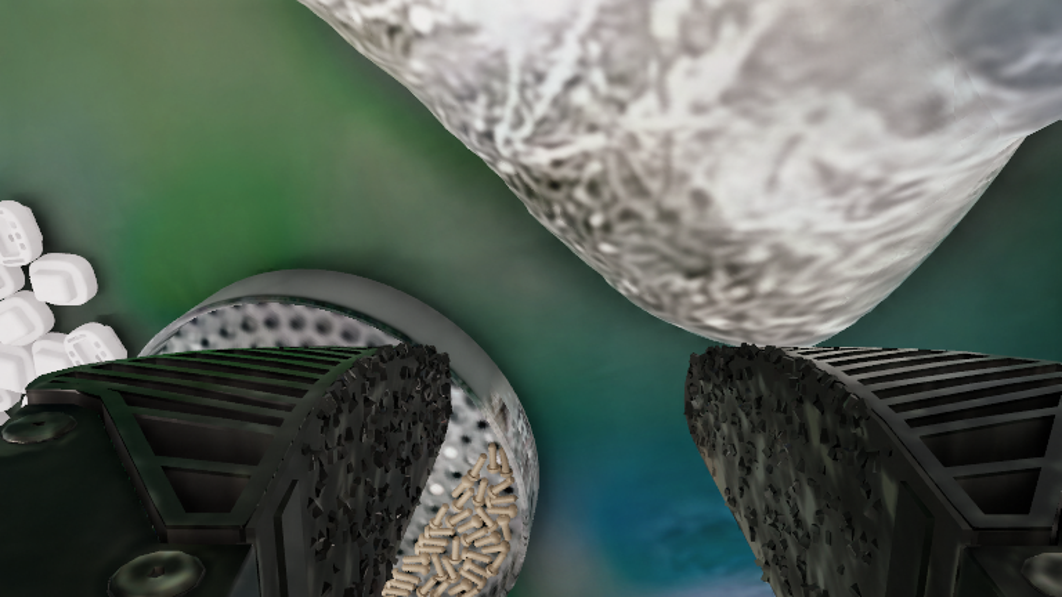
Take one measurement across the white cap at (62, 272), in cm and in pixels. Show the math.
Physical size ≈ 1.3 cm
Edge pixels: (62, 254), (62, 305)
Size in the image = 305 - 254 = 51 px
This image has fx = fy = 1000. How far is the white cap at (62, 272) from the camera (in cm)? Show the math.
Depth = focal length × physical size / size in the image = 1000 × 1.3 / 51 = 25.5 cm
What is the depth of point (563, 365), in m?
0.246
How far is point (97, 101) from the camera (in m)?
0.242
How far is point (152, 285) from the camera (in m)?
0.264
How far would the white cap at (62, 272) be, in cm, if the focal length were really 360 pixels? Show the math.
Depth = focal length × physical size / size in the image = 360 × 1.3 / 51 = 9.2 cm
